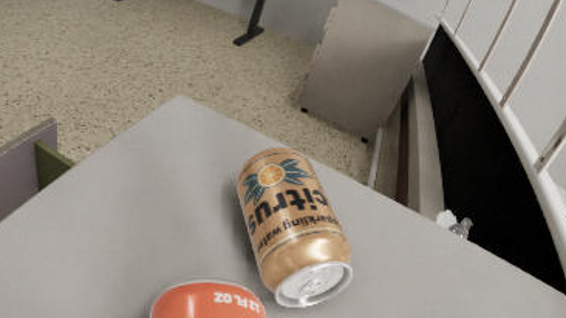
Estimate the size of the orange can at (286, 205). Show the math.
True size ~ 12.2 cm
Edges: (267, 148), (319, 302)
Size in pixels = sqrt((319 - 267)**2 + (302 - 148)**2) = 163 px
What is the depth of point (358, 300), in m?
0.271
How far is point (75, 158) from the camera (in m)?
1.535
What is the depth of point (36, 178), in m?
0.579
